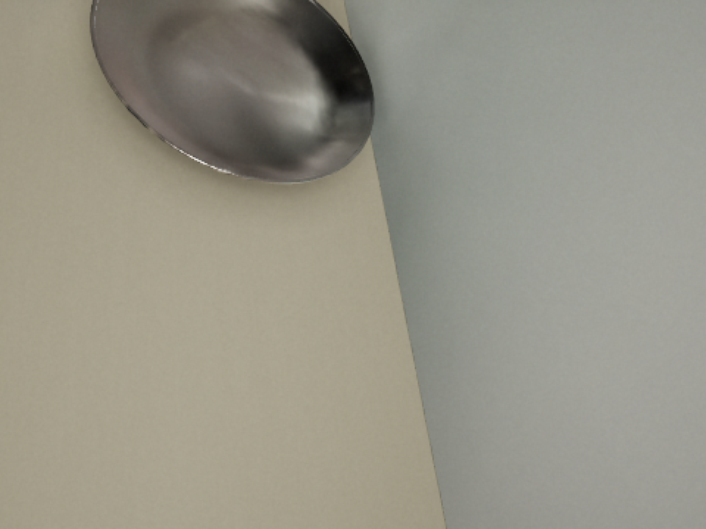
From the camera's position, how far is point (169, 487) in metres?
0.279

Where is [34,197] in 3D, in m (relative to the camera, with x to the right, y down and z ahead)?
(-0.168, -0.035, 0.307)

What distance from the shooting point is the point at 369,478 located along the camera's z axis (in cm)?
32.9

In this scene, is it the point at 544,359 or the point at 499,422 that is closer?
the point at 544,359

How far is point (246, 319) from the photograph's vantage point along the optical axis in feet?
1.098

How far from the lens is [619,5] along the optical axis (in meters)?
0.260

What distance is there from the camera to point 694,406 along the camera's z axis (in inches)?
8.62

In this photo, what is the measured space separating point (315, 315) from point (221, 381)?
0.239 ft

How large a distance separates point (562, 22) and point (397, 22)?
164 millimetres

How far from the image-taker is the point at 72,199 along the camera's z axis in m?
0.316

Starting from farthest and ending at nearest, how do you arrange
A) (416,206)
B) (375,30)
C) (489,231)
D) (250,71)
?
(375,30), (250,71), (416,206), (489,231)

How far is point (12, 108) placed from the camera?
1.056 feet

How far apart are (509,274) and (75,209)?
0.773 feet

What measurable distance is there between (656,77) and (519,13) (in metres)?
0.100

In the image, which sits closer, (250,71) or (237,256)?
(237,256)

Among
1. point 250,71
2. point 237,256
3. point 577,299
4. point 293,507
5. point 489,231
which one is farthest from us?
point 250,71

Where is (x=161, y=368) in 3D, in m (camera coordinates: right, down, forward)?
(-0.099, 0.054, 0.301)

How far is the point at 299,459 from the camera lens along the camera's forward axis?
315 mm

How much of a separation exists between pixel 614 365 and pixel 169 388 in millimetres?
213

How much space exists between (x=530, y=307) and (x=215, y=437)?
0.174m

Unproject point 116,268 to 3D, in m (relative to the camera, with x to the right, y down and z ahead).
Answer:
(-0.126, 0.002, 0.312)

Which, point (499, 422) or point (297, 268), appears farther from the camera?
point (297, 268)

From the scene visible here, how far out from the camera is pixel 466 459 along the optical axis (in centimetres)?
32.8
